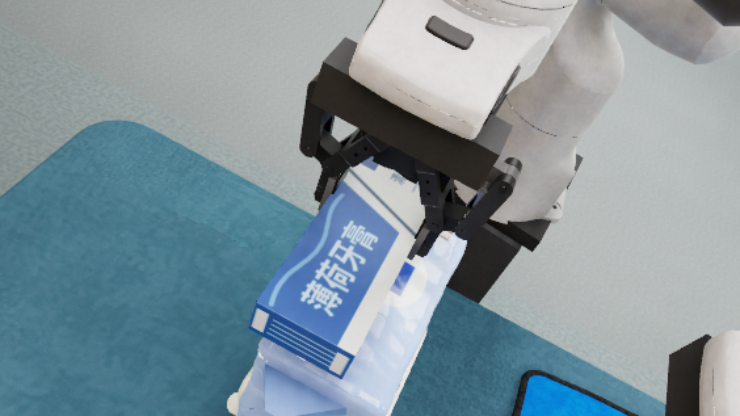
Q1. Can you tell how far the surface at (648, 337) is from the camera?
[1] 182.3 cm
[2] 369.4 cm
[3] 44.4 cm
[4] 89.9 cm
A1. 1

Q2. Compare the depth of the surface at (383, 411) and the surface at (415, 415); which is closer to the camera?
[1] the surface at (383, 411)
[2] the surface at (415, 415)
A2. 1

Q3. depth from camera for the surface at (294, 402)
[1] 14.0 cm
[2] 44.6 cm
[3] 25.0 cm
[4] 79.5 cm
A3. 2

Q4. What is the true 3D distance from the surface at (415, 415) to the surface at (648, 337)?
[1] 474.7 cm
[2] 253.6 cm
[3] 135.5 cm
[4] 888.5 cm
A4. 3

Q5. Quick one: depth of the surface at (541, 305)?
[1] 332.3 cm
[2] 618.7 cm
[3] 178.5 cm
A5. 3

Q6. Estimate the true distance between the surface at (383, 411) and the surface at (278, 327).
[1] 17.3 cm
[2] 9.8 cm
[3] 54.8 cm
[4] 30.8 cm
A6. 2

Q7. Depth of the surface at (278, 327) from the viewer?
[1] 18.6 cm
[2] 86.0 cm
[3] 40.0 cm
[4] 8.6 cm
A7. 3

